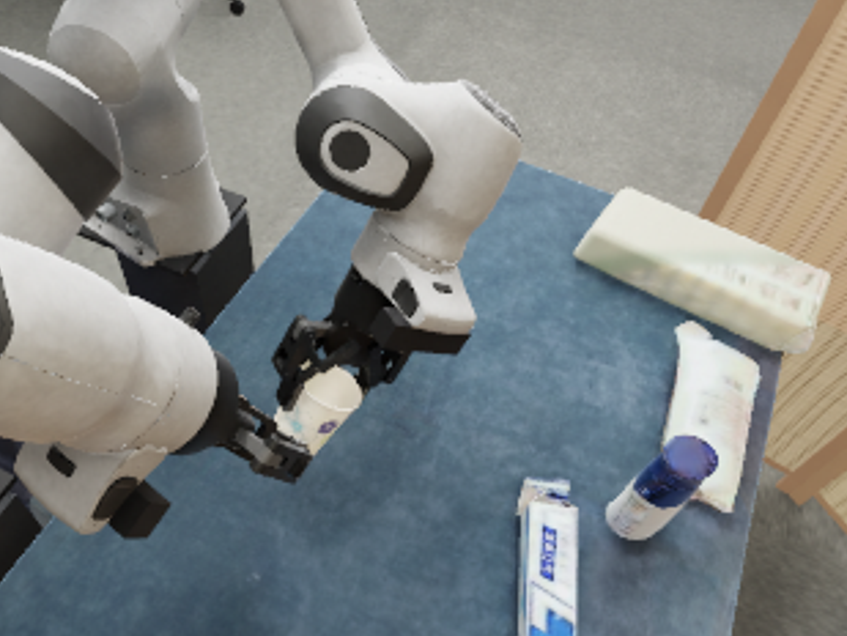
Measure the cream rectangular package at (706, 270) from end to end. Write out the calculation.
Actual size ~ 31.4 cm
Endpoints: (595, 223), (816, 318)
Apparent size = sqrt((816 - 595)**2 + (318 - 223)**2) = 241 px
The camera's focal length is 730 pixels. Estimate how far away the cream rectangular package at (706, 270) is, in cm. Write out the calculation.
Distance = focal length * actual size / apparent size = 730 * 31.4 / 241 = 95.1 cm
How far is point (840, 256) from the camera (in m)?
1.264
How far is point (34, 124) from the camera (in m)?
0.354
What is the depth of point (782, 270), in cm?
101.4
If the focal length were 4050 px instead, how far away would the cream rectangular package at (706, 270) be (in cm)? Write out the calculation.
Distance = focal length * actual size / apparent size = 4050 * 31.4 / 241 = 527.7 cm
